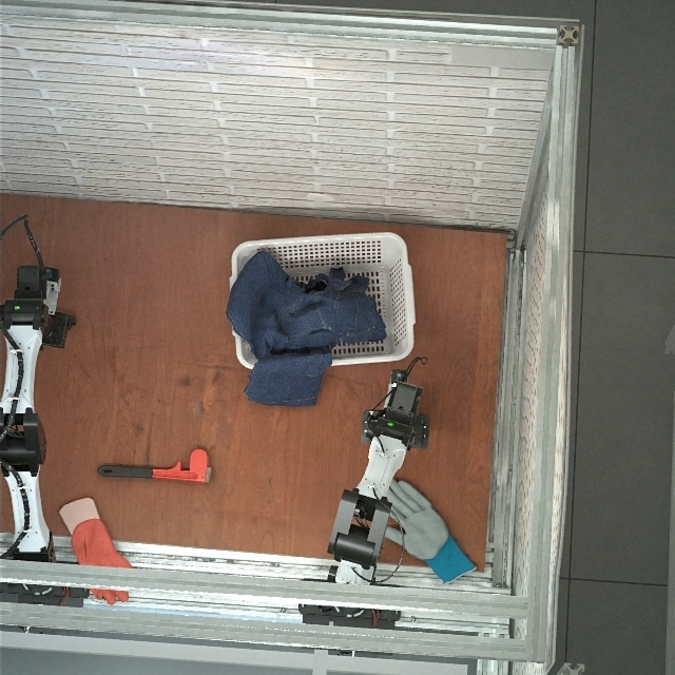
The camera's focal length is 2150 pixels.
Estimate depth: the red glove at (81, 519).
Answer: 4.24 meters.
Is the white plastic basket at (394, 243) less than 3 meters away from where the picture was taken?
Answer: No.
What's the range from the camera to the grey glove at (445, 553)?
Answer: 4.21 meters.
